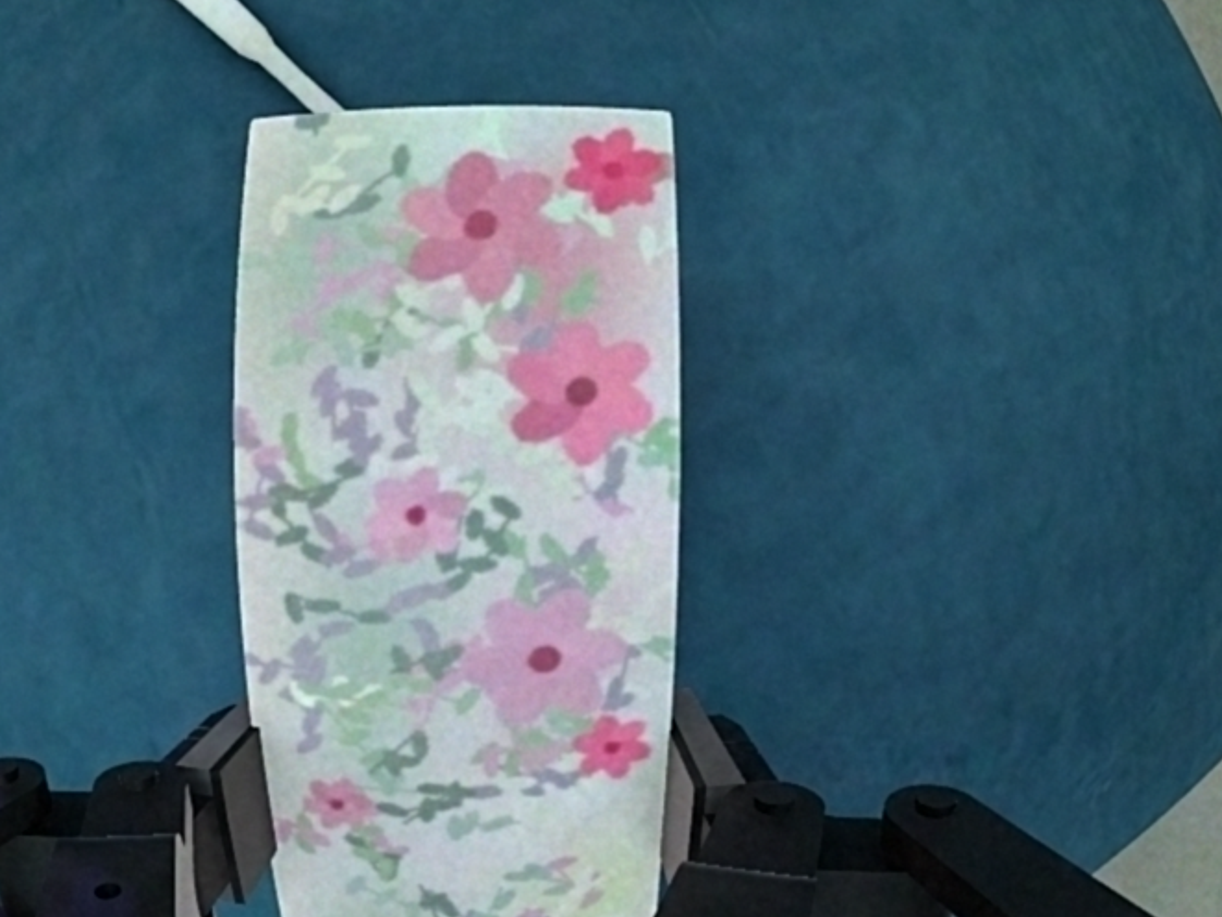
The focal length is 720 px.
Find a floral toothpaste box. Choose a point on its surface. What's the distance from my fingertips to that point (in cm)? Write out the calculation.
Where the fingertips would meet: at (473, 747), depth ≈ 11.4 cm
Floral toothpaste box: at (525, 781), depth ≈ 9.5 cm
Forward = object depth - fingertip depth = 9.5 - 11.4 = -1.9 cm
Right of the fingertips ≈ 0.9 cm
Down from the fingertips ≈ -0.3 cm
Distance = √(forward² + right² + down²) = √((-1.9)² + 0.9² + (-0.3)²) = 2.1 cm
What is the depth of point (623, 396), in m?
0.093
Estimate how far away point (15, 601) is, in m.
0.184
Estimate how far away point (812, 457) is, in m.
0.181
